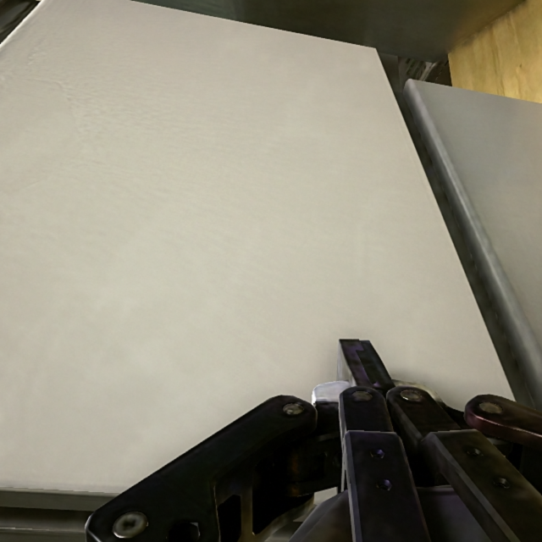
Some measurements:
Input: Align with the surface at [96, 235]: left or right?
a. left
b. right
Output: a. left
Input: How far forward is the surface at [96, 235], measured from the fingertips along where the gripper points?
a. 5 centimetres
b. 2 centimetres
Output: a. 5 centimetres
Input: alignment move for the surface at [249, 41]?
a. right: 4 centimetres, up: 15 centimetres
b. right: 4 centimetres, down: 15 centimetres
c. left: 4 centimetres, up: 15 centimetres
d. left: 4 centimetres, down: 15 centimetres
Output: c. left: 4 centimetres, up: 15 centimetres
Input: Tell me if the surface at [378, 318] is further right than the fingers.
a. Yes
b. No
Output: a. Yes
